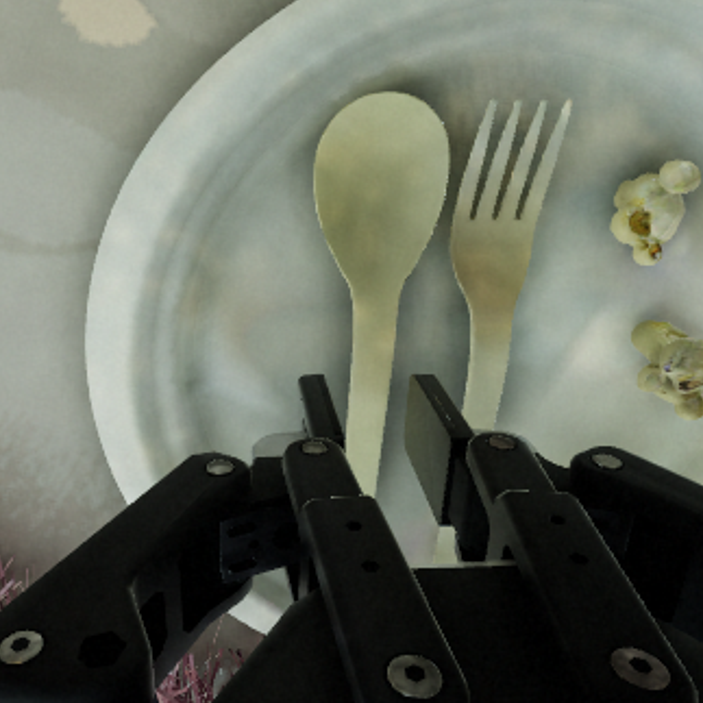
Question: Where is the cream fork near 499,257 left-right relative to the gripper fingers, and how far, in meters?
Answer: Right by 0.040 meters.

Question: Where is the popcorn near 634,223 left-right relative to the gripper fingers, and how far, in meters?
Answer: Right by 0.072 meters.

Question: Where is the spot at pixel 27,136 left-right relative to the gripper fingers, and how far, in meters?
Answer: Left by 0.088 meters.

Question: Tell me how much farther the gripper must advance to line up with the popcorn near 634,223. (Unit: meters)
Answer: ~0.019 meters.

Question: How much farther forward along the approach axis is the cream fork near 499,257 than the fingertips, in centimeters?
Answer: ~2.7 centimeters.

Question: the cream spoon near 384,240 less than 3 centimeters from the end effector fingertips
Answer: Nope.

